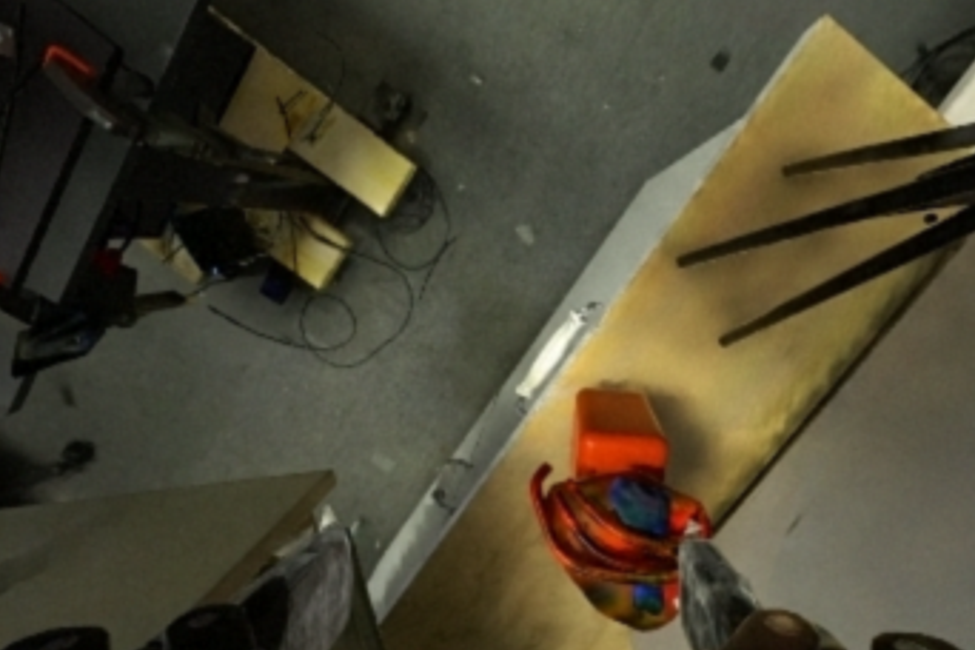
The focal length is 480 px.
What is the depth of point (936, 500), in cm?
22.8
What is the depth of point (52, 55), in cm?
45.4
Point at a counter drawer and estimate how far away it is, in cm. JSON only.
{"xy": [543, 366], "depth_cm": 45.9}
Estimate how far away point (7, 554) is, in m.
0.221
